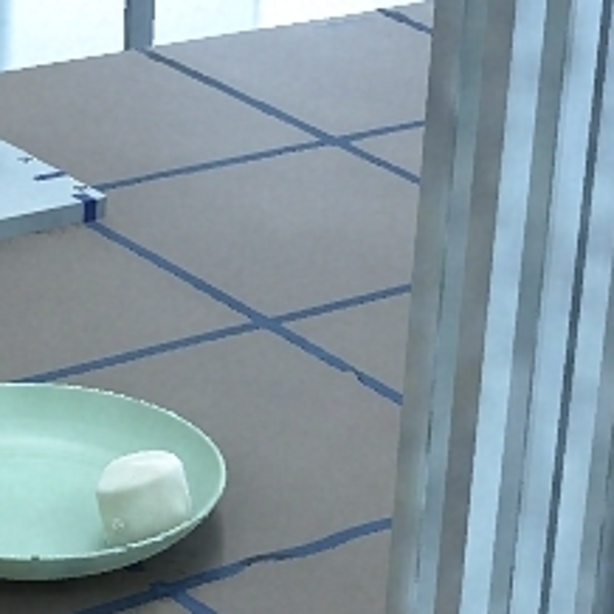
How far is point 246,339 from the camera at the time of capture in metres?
1.627

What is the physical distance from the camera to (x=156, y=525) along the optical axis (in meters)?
1.340

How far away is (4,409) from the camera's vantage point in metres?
1.471

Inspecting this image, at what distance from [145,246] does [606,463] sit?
103.0cm

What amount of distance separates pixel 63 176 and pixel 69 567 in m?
0.555

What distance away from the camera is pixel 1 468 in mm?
1436

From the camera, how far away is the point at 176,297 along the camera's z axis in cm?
168.0

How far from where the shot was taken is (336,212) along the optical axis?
1831mm

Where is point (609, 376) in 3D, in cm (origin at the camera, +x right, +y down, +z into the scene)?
(8.0, 1.8, 73.4)

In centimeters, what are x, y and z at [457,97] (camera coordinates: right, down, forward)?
(3.7, -5.2, 68.1)

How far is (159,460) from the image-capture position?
4.471 ft

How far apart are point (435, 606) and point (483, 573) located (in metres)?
0.017

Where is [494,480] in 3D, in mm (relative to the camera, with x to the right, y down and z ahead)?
(48, 44, 709)

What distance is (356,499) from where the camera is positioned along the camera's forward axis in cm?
144.2

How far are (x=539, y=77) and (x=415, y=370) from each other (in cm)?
8.5

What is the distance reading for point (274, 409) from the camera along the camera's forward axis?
153.9 centimetres
